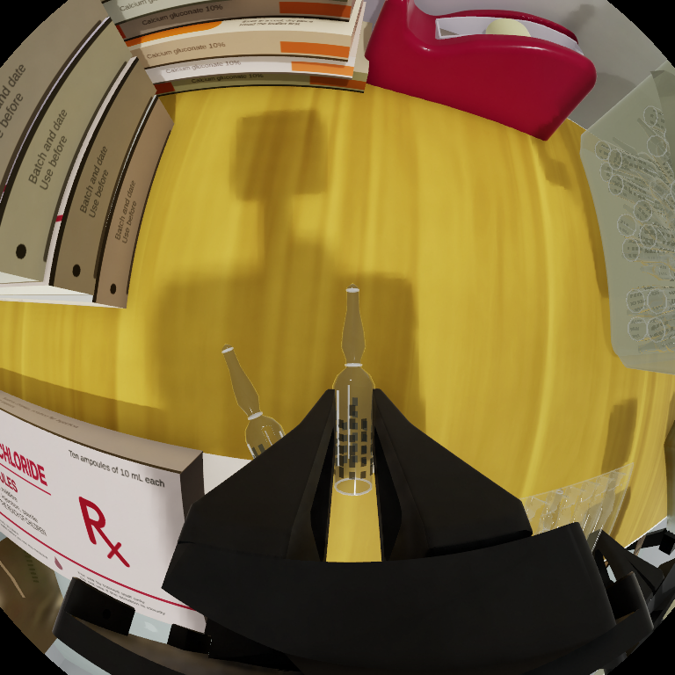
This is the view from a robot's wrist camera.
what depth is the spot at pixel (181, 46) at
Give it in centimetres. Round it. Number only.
8
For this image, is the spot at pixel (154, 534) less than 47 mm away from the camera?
no
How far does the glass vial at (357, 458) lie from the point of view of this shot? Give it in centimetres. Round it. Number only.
11
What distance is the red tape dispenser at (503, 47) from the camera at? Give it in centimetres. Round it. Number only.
8
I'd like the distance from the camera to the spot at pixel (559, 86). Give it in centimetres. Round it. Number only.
9
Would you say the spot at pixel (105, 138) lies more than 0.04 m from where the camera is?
yes
